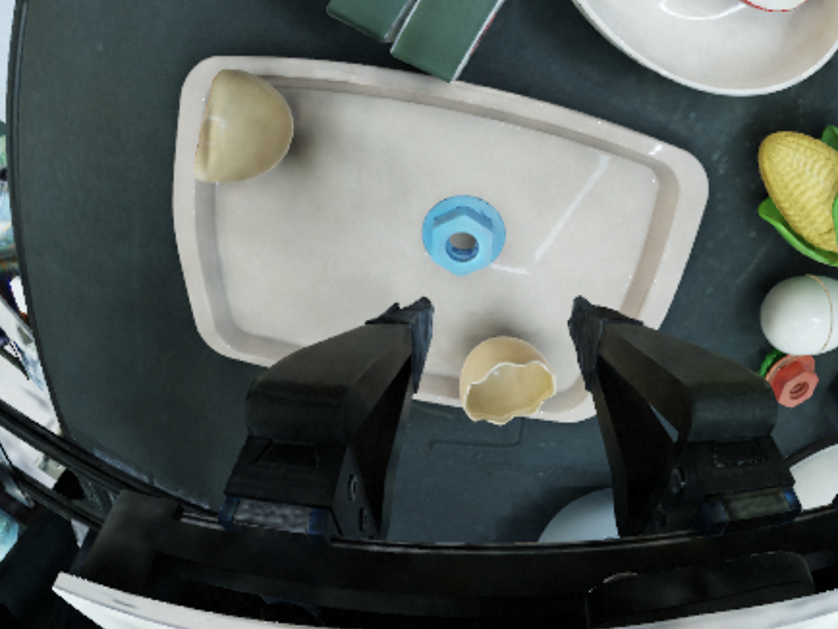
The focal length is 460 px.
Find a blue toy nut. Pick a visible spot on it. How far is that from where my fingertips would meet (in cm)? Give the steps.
Where the fingertips would meet: at (502, 308), depth ≈ 15.1 cm
Blue toy nut: at (491, 230), depth ≈ 17.3 cm
Ahead = object depth − fingertip depth = 17.3 − 15.1 = 2.2 cm
Right of the fingertips ≈ -0.3 cm
Down from the fingertips ≈ -3.1 cm
Total distance = √(ahead² + right² + down²) = √(2.2² + (-0.3)² + (-3.1)²) = 3.8 cm
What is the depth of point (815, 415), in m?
0.258
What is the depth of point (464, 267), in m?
0.182
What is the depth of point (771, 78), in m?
0.123
